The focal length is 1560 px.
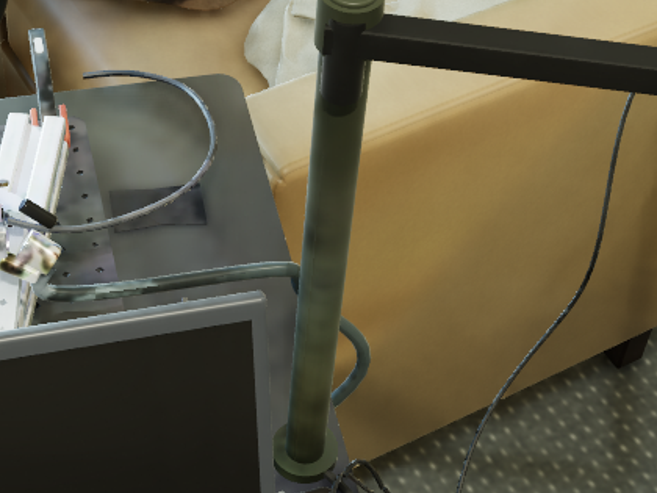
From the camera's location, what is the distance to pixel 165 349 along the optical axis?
0.72 metres

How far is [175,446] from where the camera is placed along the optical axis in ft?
2.46

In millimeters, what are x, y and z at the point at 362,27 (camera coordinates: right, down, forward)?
(17, -107, 772)

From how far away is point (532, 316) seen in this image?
1.78 meters

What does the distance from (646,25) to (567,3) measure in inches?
3.11

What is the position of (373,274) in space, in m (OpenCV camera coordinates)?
(0.044, 0.028, 1.536)

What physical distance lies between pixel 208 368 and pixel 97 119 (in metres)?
0.62

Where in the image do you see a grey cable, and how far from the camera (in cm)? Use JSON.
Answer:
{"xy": [202, 104], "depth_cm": 128.6}

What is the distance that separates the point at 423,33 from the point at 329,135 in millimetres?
89

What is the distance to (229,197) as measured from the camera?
126.5cm

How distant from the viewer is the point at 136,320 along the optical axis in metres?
0.71

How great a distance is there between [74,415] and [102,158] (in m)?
0.58

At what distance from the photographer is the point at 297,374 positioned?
102.0 cm

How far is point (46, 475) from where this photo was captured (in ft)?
2.42

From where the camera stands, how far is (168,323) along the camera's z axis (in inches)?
28.06
